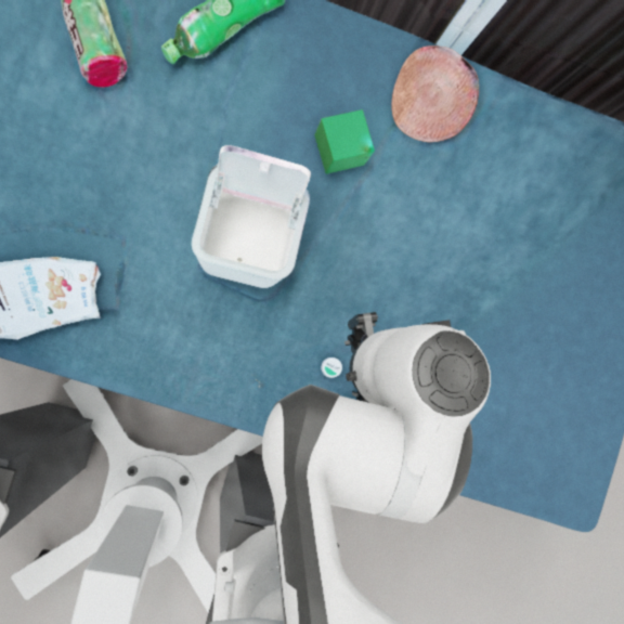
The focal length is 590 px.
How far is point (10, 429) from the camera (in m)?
1.093
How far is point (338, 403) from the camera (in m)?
0.519
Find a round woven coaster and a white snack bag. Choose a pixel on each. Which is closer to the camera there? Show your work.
Round woven coaster: at (425, 79), depth: about 103.2 cm
White snack bag: at (29, 301), depth: about 86.6 cm
Depths: 86.6 < 103.2
Answer: white snack bag
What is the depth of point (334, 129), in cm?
93.1
